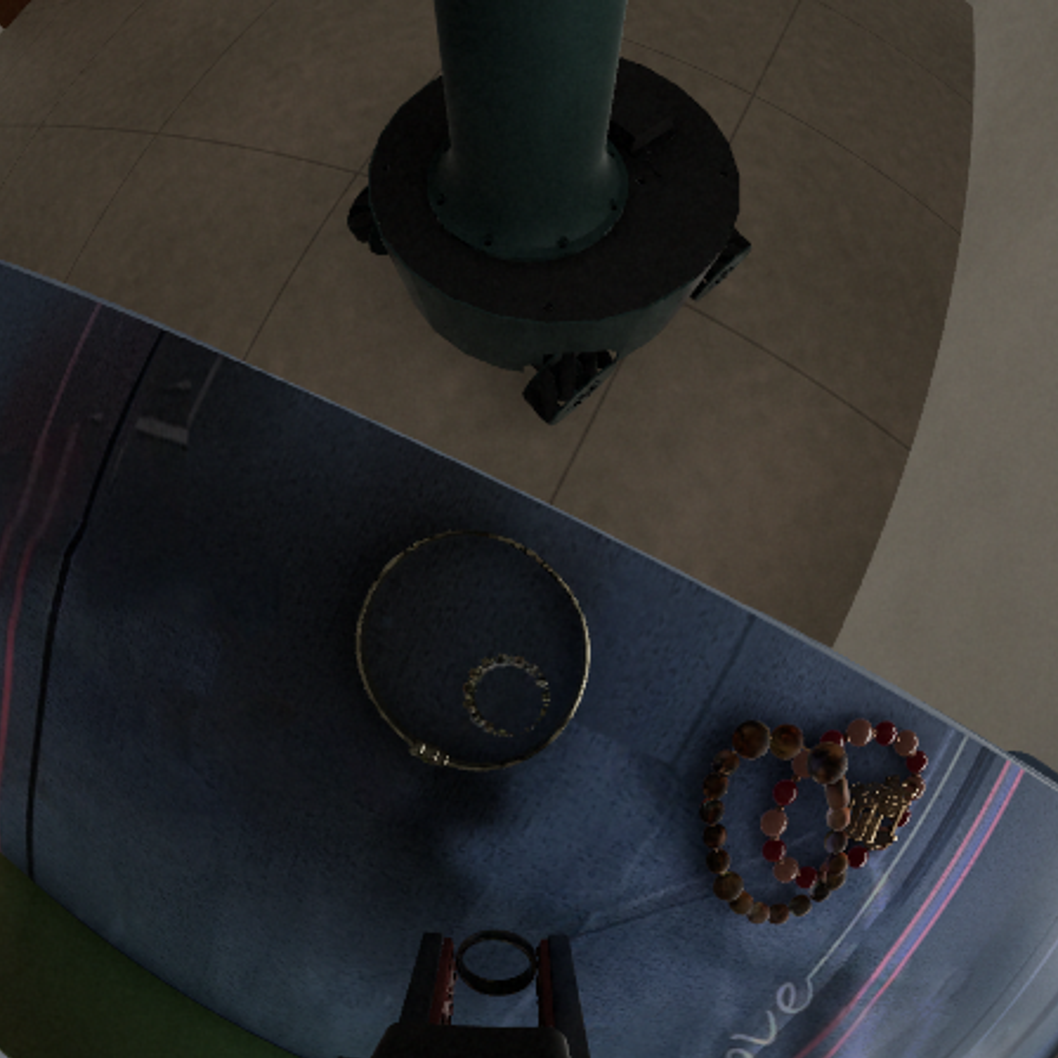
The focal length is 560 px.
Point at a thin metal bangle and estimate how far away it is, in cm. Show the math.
Pixel: (433, 756)
Opposite edges: (387, 565), (556, 735)
Size in pixels = √((556 − 387)² + (735 − 565)²) = 240 px
True size ≈ 6.0 cm
Distance from the camera = focal length × true size ÷ size in pixels = 560 × 6.0 ÷ 240 = 14.0 cm
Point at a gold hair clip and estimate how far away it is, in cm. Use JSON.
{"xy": [870, 837], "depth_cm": 12.6}
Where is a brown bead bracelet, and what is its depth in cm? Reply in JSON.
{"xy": [825, 768], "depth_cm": 12.6}
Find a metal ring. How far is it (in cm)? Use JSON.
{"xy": [520, 981], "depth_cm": 12.2}
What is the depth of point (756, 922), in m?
0.139
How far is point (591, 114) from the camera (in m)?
0.390
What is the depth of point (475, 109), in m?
0.380
